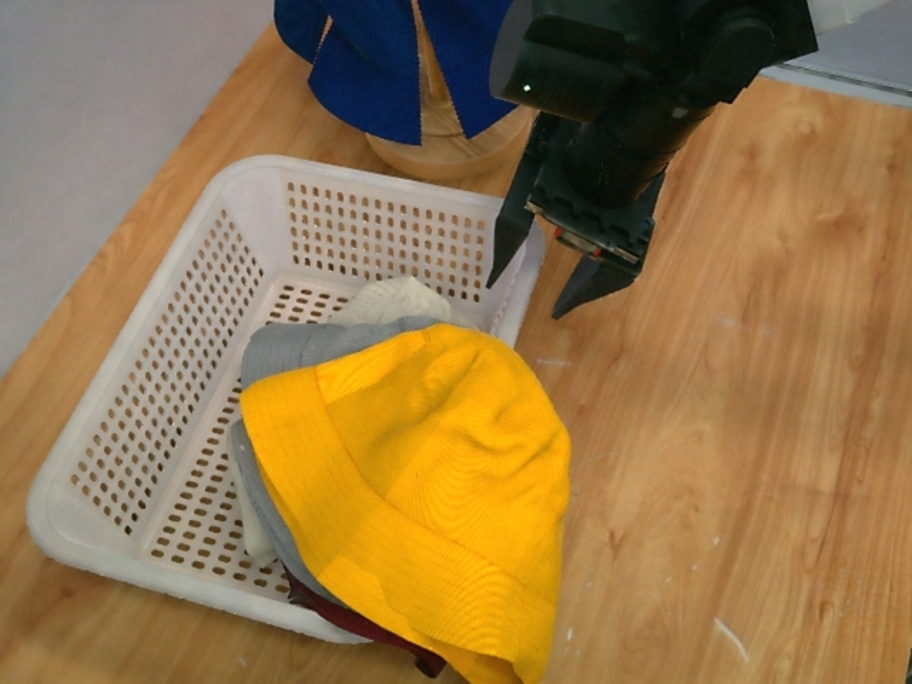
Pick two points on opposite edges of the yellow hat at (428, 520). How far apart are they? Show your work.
True span ≈ 17.0 cm
Opposite edges: (303, 562), (569, 475)
Apparent span = √((569 - 303)² + (562 - 475)²) = 280 px
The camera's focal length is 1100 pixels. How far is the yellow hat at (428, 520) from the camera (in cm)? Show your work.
Distance from the camera = focal length · true span / apparent span = 1100 · 17.0 / 280 = 66.8 cm
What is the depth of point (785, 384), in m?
0.845
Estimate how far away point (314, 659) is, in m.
0.737
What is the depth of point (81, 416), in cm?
72.9
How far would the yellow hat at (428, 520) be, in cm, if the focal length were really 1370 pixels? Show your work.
Distance from the camera = focal length · true span / apparent span = 1370 · 17.0 / 280 = 83.2 cm
